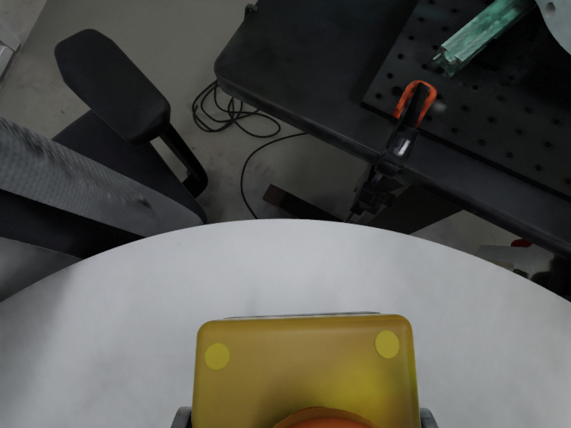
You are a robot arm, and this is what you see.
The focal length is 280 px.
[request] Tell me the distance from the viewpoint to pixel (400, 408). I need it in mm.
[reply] 83 mm
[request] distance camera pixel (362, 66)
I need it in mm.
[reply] 284 mm
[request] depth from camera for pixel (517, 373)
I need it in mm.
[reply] 223 mm
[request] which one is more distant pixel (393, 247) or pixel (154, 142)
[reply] Pixel (154, 142)
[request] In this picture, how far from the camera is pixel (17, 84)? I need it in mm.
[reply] 1214 mm
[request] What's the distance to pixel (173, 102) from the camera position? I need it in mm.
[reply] 1161 mm
